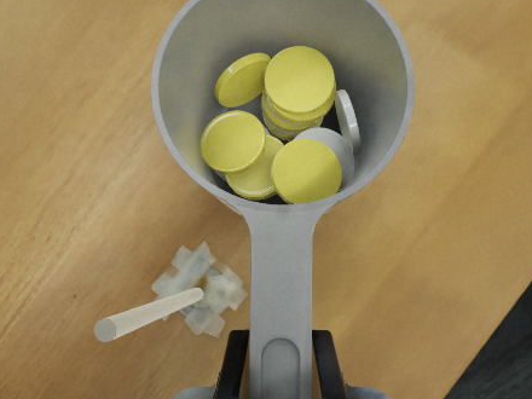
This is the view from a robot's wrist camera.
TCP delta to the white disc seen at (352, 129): 3 centimeters right; 7 centimeters up; 4 centimeters forward.
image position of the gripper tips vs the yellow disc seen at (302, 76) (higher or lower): Lower.
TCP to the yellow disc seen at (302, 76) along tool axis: 6 centimeters.
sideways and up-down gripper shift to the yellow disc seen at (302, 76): 1 centimeter right; 9 centimeters up.
